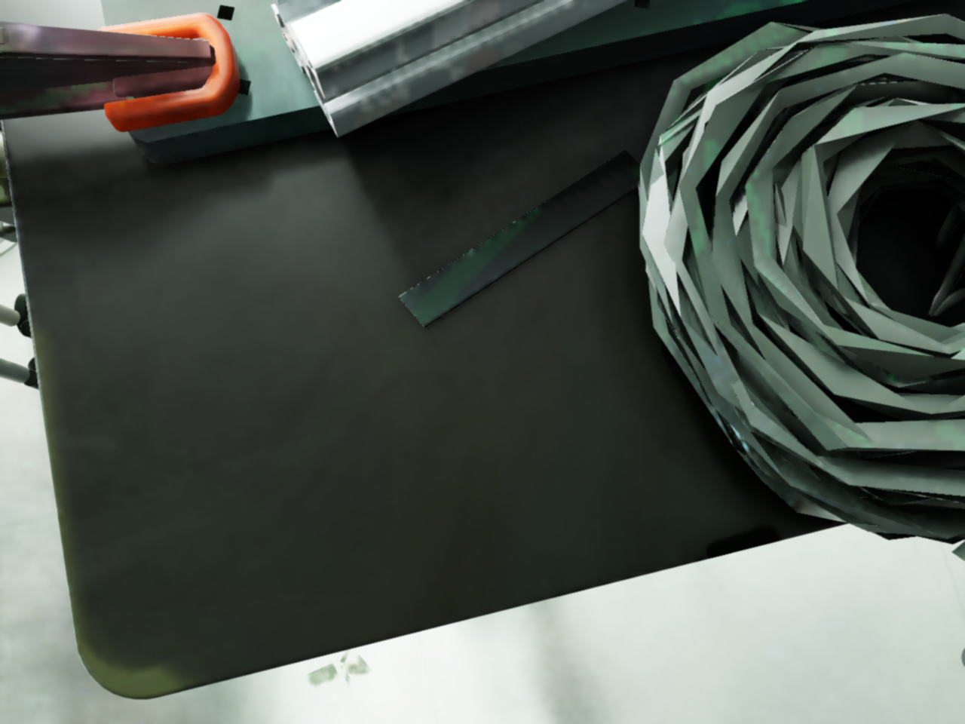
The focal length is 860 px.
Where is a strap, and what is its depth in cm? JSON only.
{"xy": [627, 170], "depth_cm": 27.0}
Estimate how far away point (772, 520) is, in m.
0.25
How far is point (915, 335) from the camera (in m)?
0.22
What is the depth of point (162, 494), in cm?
25.0
